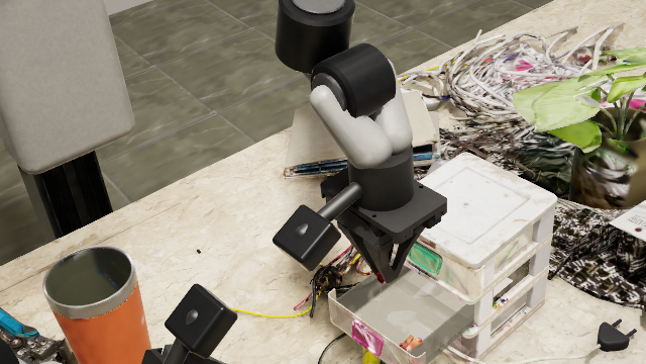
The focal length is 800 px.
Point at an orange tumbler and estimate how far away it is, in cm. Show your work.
Location: (102, 332)
Opposite edges: (55, 317), (142, 299)
Span in pixels = √((142 − 55)² + (317 − 299)²) = 89 px
True span ≈ 8.3 cm
Distance = focal length × true span ÷ span in pixels = 800 × 8.3 ÷ 89 = 74.6 cm
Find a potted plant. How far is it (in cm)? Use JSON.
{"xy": [568, 103], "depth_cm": 88.5}
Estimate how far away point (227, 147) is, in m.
2.502
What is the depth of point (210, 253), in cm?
102.8
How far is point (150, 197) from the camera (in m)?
1.133
